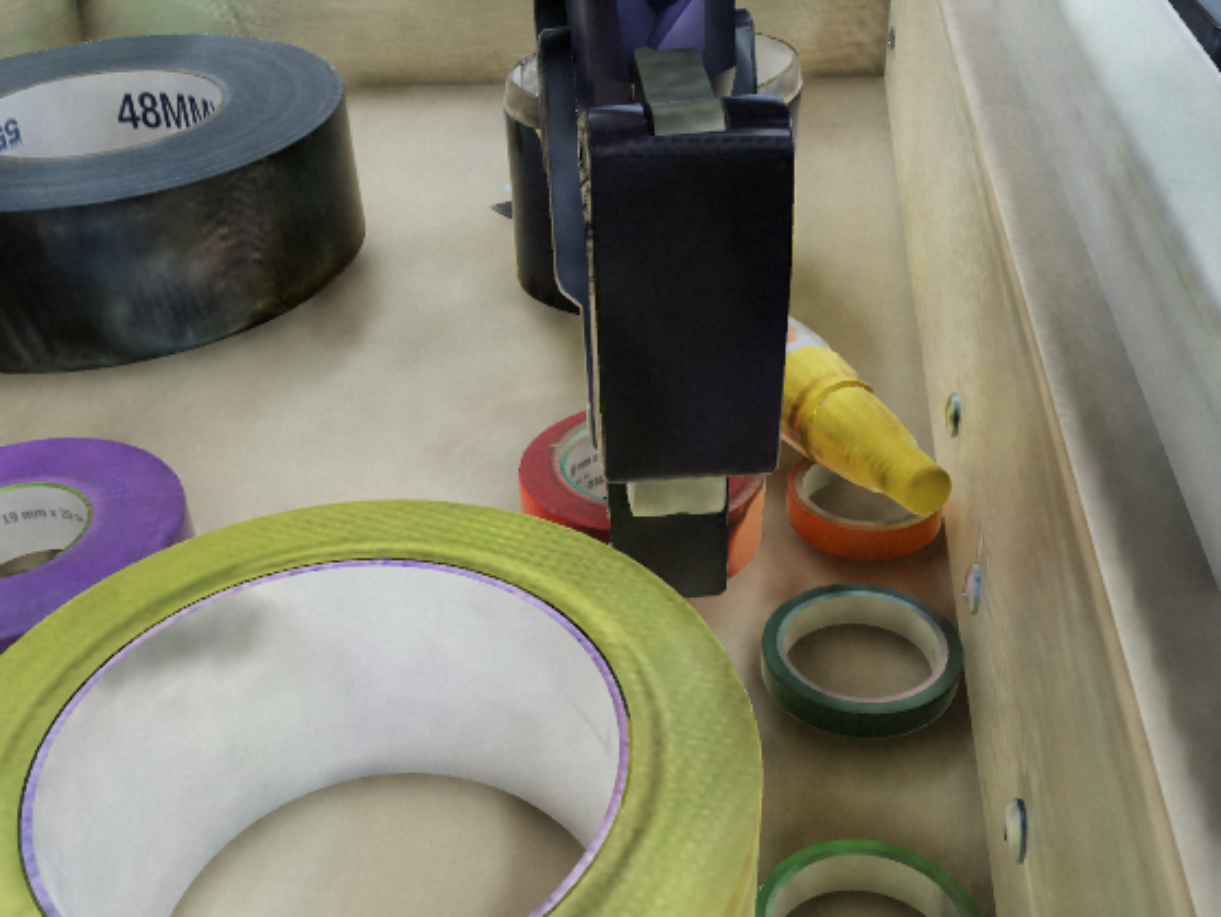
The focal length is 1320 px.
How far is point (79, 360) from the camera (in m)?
0.365
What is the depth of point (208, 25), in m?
0.544
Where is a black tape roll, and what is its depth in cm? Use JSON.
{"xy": [158, 152], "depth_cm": 36.8}
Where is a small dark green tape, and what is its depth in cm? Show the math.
Pixel: (885, 721)
Opposite edges: (761, 660), (962, 660)
Size in pixels = 962 − 761 = 201 px
True size ≈ 3.6 cm
Distance from the camera = focal length × true size / size in pixels = 1320 × 3.6 / 201 = 23.6 cm
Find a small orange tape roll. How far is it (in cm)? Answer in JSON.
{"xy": [799, 482], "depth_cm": 28.4}
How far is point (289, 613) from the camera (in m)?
0.210
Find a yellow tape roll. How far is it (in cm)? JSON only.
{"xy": [375, 659], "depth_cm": 21.9}
